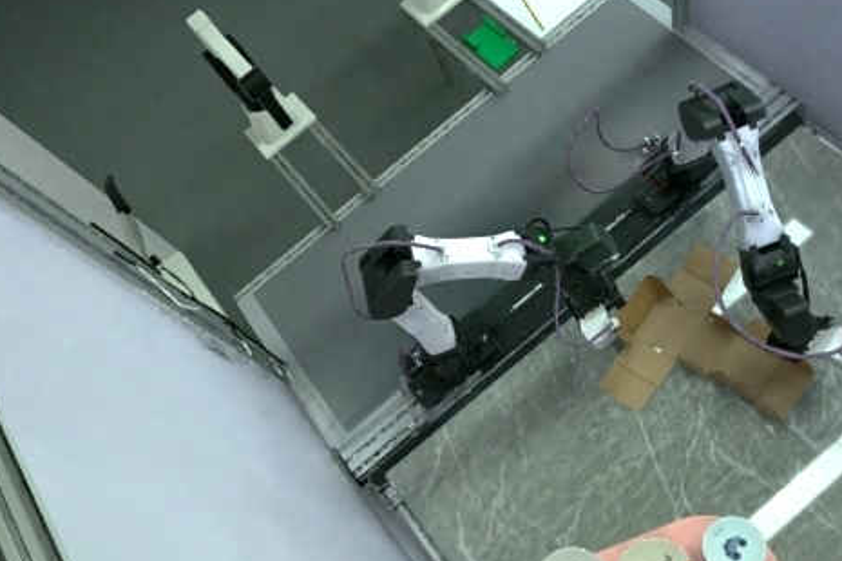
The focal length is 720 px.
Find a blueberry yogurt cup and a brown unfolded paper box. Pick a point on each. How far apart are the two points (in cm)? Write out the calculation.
Blueberry yogurt cup: pixel (728, 552), depth ≈ 84.8 cm
Brown unfolded paper box: pixel (754, 368), depth ≈ 133.6 cm
Offset in the image plane ≈ 29.7 cm
Depth offset = 133.6 − 84.8 = 48.8 cm
Distance = √(offset in the image plane² + depth offset²) = √(29.7² + 48.8²) = 57.1 cm
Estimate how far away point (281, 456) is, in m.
1.196
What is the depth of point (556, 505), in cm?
133.7
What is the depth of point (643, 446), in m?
1.337
